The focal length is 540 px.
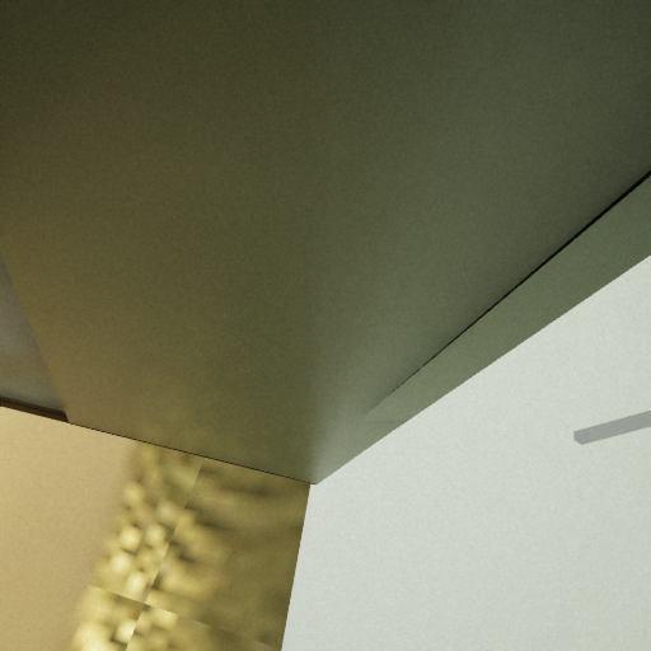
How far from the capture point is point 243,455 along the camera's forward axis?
2442 mm

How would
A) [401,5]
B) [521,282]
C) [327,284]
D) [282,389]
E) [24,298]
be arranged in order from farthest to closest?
[282,389]
[24,298]
[327,284]
[521,282]
[401,5]

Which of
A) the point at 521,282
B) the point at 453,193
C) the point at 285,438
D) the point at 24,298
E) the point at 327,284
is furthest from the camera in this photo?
the point at 285,438

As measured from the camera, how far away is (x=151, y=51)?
0.751 m

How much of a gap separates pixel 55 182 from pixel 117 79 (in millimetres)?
319

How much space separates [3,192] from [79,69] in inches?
16.34

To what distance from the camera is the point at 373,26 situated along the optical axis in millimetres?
669

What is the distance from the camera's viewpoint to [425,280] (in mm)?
1095

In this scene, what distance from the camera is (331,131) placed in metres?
0.817

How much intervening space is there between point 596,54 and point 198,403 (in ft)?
5.349

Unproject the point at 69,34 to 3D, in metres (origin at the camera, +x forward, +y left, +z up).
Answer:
(0.751, 0.354, 0.401)

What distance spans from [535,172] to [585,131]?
0.296 ft

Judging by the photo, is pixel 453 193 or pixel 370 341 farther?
pixel 370 341

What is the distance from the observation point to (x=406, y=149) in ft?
2.696

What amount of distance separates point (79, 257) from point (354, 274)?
0.635m

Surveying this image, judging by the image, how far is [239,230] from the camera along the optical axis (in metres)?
1.059

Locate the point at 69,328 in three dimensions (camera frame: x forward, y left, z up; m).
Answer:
(1.586, 0.747, -0.009)

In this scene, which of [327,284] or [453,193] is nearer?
[453,193]

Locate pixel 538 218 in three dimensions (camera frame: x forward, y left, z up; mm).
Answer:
(896, -351, 177)

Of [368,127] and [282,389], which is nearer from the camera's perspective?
[368,127]

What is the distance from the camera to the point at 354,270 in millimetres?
1106

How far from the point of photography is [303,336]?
1384 millimetres

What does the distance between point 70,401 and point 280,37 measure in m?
1.890
